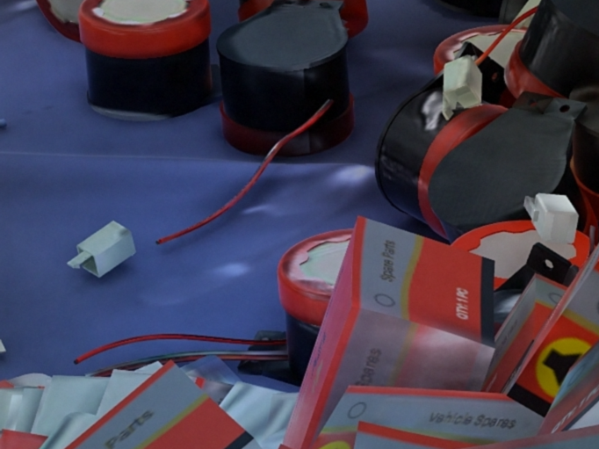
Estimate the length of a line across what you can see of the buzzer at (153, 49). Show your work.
Physical size ≈ 4.9 cm
Opposite edges: (85, 58), (208, 43)
Size in the image = √((208 - 85)² + (58 - 43)²) = 124 px
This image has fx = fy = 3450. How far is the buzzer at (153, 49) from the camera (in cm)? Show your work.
Distance = focal length × physical size / size in the image = 3450 × 4.9 / 124 = 136.3 cm
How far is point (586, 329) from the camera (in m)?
0.821
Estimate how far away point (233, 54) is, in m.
1.319
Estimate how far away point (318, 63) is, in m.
1.311
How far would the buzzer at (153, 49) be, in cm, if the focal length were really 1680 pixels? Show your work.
Distance = focal length × physical size / size in the image = 1680 × 4.9 / 124 = 66.4 cm
